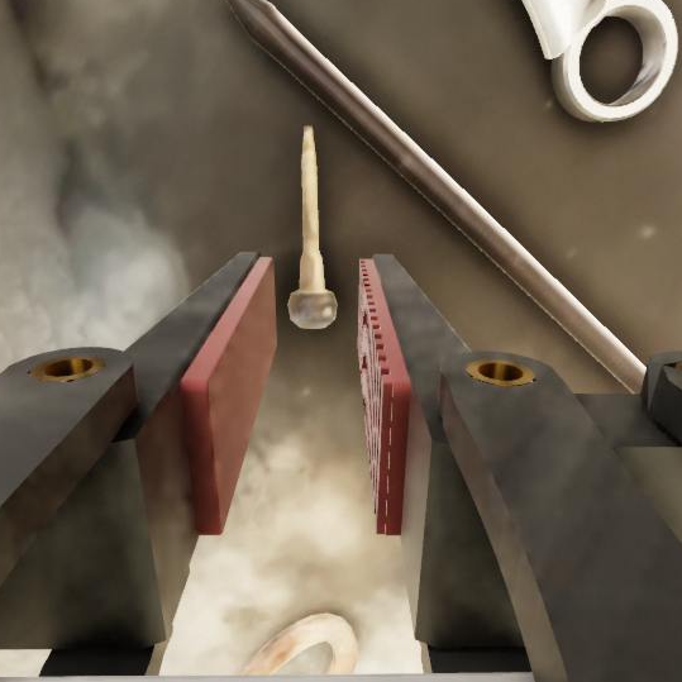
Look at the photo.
Determine whether the long screwdriver at column 585, row 325 is within 100 millimeters of the end-effector fingertips. Answer yes or no. yes
What vertical offset, in the gripper frame, lies between the silver ring spanner at column 561, row 19 and the gripper's approach axis, in millimetres? up 59 millimeters
Does the hand's line of travel pass the spot at column 396, row 599 at a distance of 50 millimeters or less? Answer yes or no. no
How far must the fingertips go to be at the spot at column 322, row 666, in millimetres? roughly 154 millimeters
How distant is the spot at column 654, row 28 from the gripper fingertips, in millimetres? roughly 97 millimeters
Is it a move to the right to line the TCP up with the silver ring spanner at column 561, row 19? Answer yes or no. yes
